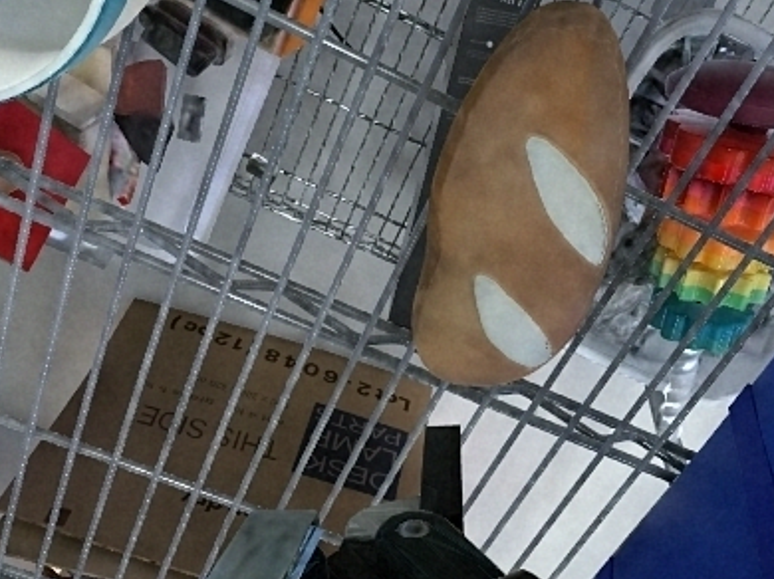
Prompt: Say how the jaws should travel, in their own frame, to arrive at the spot at pixel 767,578. A rough figure will do.
Response: 3 in right, 3 in down and 3 in forward.

Prompt: In image terms, is the spot at pixel 753,522 left of the end effector? Answer yes or no.
Response: No.

Prompt: How far forward is the spot at pixel 753,522, measured from the fingertips along where the gripper points? A rough figure will do.
Response: 4 in.

Prompt: On the wrist camera, does the arm need to shift up or down to be pointed dead at the spot at pixel 753,522?
Response: Down.

